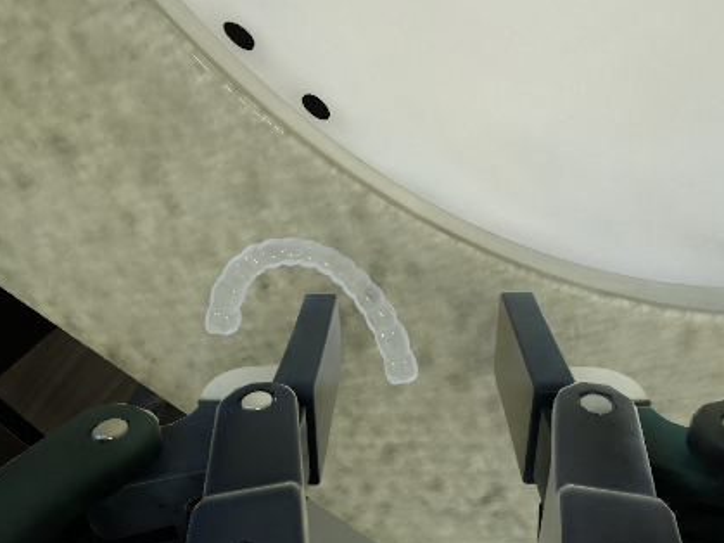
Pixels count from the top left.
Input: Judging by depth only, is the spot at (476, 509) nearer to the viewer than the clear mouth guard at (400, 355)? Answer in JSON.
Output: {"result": false}
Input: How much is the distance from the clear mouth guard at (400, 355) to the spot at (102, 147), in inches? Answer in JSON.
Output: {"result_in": 4}
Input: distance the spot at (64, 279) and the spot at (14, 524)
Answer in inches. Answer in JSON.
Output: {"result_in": 5}
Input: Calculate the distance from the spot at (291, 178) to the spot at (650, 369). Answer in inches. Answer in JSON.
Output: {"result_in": 5}
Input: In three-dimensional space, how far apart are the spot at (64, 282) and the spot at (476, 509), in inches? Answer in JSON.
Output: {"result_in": 6}
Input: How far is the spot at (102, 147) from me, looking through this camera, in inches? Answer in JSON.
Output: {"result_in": 6}
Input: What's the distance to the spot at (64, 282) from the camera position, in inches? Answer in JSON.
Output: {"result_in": 7}
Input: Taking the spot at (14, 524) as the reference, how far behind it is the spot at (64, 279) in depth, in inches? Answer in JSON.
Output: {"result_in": 4}
